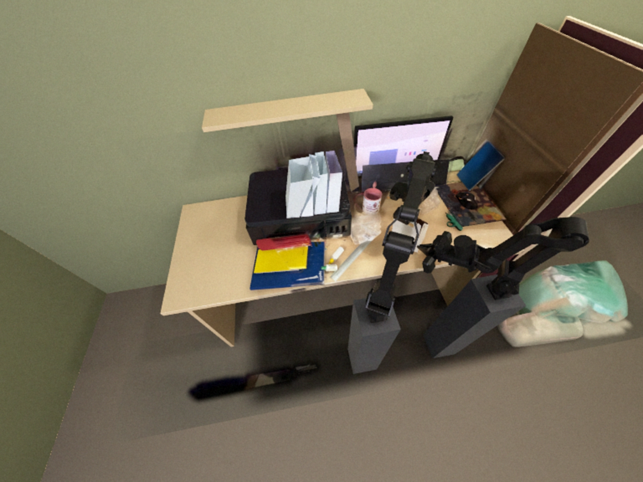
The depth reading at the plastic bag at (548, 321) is 1.53 m.
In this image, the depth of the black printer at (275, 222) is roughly 1.08 m.
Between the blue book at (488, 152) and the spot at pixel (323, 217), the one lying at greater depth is the blue book at (488, 152).
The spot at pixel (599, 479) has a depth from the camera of 1.22 m.
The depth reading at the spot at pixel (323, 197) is 1.00 m.
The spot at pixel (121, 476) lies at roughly 1.31 m from the camera.
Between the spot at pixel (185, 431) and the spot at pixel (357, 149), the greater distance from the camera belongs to the spot at pixel (185, 431).
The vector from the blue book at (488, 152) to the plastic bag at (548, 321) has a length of 1.08 m.
